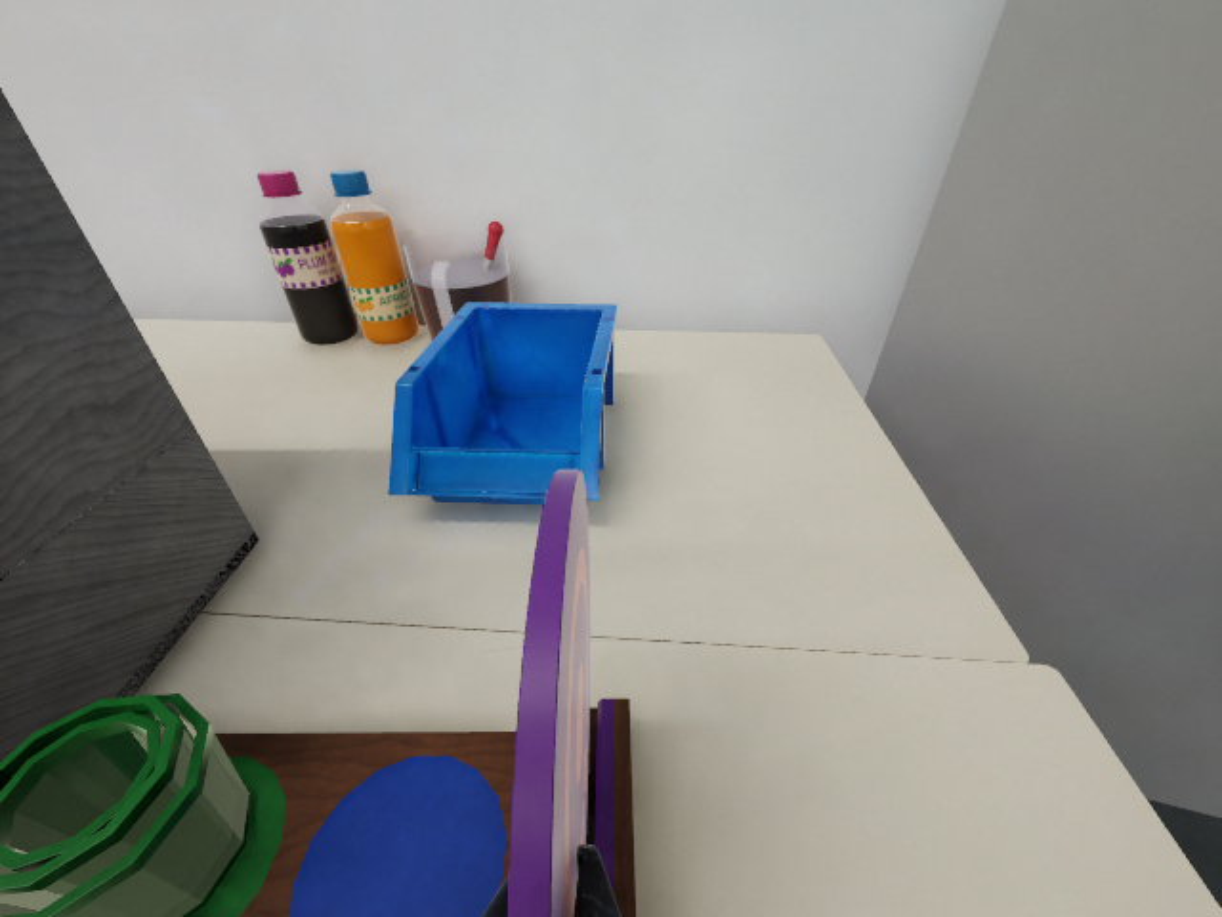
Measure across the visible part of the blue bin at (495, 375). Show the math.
Actual size ≈ 12.2 cm
Opposite edges: (395, 397), (604, 406)
Apparent size = √((604 - 395)² + (406 - 397)²) = 209 px
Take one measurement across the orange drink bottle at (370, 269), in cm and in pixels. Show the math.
Actual size ≈ 5.5 cm
Opposite edges: (345, 276), (402, 262)
Apparent size = √((402 - 345)² + (276 - 262)²) = 59 px
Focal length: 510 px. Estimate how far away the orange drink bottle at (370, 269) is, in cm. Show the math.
Distance from the camera = focal length × actual size / apparent size = 510 × 5.5 / 59 = 47.5 cm
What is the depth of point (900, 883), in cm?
17.2
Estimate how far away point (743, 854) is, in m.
0.179
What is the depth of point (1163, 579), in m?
0.630
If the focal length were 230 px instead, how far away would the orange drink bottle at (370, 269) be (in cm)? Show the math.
Distance from the camera = focal length × actual size / apparent size = 230 × 5.5 / 59 = 21.4 cm
